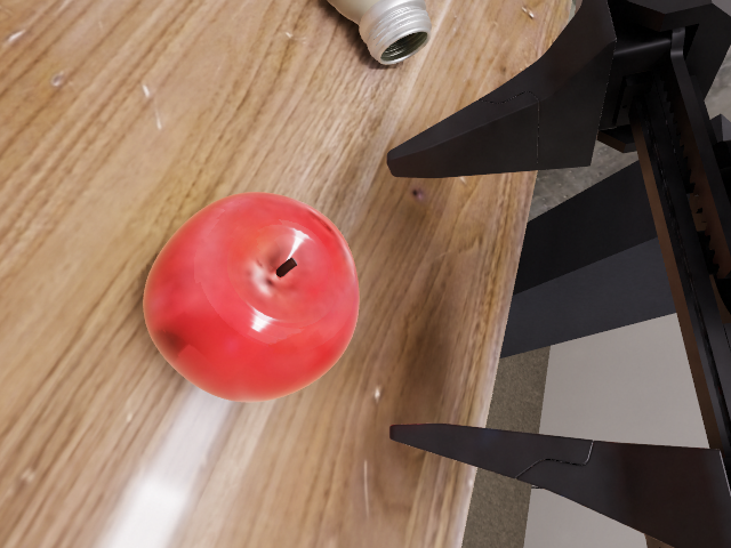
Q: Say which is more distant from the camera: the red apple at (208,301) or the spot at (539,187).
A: the spot at (539,187)
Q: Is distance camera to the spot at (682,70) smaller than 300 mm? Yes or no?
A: yes
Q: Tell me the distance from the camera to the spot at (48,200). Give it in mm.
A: approximately 190 mm
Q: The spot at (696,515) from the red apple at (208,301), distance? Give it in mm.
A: approximately 121 mm
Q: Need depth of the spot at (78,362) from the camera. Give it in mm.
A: approximately 177 mm
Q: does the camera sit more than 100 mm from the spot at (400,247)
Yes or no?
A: yes
